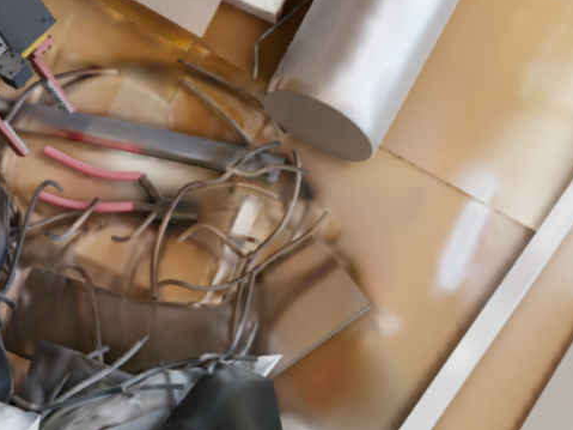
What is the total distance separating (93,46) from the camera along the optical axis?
455.4 cm

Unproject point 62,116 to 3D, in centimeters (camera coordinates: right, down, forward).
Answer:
(-22.0, -9.6, 451.0)

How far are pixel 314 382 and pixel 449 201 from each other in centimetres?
23.3

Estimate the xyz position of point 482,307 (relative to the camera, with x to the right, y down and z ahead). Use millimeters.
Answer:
(191, 90, 4478)

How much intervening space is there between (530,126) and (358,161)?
180 millimetres

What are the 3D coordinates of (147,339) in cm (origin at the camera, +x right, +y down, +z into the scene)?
(-13.4, 12.0, 442.8)

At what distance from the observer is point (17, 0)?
14.404 ft

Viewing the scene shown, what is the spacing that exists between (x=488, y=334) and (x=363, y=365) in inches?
4.92

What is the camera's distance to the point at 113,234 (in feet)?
14.71

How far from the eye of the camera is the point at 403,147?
453.1 centimetres

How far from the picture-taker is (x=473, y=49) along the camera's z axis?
4.57m

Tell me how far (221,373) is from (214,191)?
8.70 inches

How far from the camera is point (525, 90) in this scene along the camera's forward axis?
4.56 m

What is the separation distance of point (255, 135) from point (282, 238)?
0.11 meters

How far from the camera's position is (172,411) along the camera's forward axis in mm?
4352

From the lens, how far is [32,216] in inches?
176.53

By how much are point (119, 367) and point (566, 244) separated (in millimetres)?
459

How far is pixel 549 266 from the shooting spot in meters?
4.50
